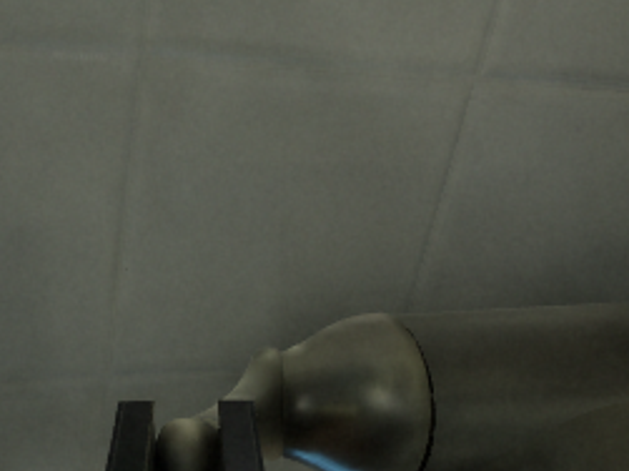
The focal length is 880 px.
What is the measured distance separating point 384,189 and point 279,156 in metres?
0.041

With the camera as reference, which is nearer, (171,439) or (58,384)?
(171,439)

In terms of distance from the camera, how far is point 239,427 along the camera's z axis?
15.9 centimetres

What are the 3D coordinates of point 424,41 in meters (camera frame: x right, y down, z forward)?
(0.033, -0.060, 0.282)

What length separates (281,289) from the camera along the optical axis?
304 mm

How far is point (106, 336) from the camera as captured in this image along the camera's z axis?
11.23 inches

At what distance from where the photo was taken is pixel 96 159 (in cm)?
25.6

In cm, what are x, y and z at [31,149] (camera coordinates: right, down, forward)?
(-8.1, -2.5, 24.7)

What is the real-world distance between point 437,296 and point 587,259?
6.3 centimetres

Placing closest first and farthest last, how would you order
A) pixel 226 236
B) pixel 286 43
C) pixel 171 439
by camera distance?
pixel 171 439 → pixel 286 43 → pixel 226 236

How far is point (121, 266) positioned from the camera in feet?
0.906

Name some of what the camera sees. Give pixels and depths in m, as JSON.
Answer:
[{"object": "faucet", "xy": [592, 452], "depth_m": 0.261}]

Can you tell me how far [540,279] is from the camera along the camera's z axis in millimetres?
348

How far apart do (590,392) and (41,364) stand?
0.169m

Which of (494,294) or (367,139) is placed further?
(494,294)

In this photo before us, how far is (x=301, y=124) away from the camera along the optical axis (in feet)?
0.912

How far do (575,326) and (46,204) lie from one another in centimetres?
16.2

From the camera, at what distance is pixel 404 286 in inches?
12.76
